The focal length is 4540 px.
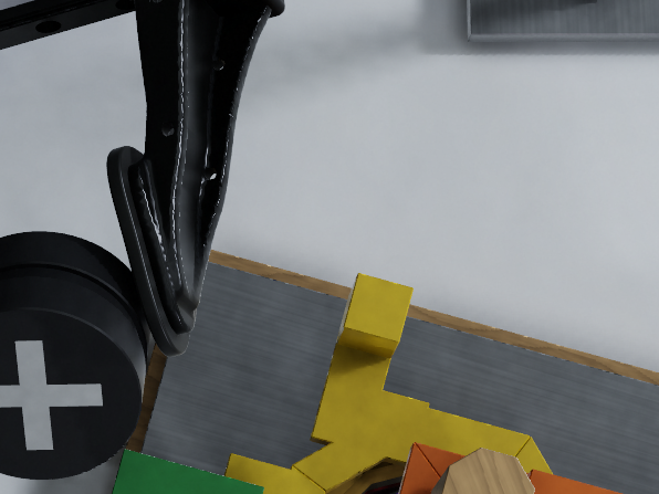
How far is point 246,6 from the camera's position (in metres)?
1.062

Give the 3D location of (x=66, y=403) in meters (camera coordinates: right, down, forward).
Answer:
(-0.058, 0.035, 1.003)

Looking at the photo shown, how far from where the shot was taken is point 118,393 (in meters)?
1.001

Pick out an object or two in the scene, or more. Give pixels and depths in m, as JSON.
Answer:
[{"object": "black cylinder", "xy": [12, 332], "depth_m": 0.992}]

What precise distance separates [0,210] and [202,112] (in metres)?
0.168

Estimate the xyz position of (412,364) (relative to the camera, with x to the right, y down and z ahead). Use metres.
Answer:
(0.022, 0.030, 1.180)

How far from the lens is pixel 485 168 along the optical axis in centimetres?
121.2

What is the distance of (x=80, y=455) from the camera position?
1011mm

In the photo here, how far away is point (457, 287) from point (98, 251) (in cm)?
21.1

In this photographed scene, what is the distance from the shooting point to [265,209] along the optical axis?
3.957 feet

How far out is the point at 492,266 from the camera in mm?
1207

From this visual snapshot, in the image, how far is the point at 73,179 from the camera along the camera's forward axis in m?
1.204

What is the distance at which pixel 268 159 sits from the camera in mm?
1208

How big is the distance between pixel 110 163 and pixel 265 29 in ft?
0.691
